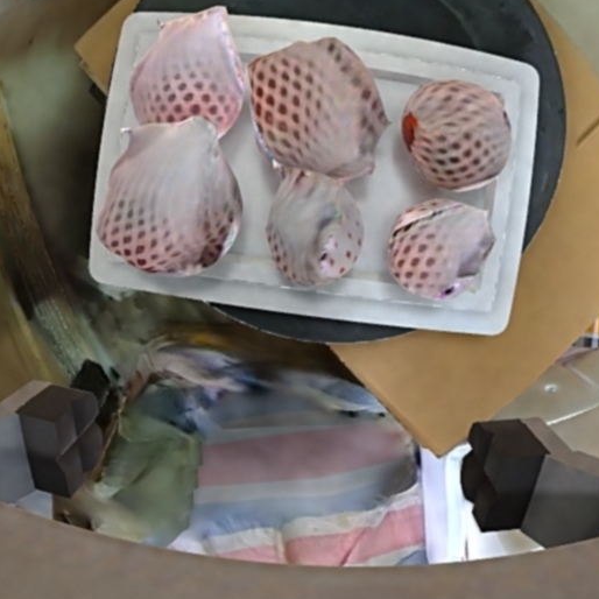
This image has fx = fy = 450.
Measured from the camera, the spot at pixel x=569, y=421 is 0.41 m away.
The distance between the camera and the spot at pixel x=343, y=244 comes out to 0.26 m.
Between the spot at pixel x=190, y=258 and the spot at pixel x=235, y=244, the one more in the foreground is the spot at pixel x=190, y=258.
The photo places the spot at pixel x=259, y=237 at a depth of 0.32 m.
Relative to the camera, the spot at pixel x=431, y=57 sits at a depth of 0.29 m.
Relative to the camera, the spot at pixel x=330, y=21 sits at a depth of 0.30 m.
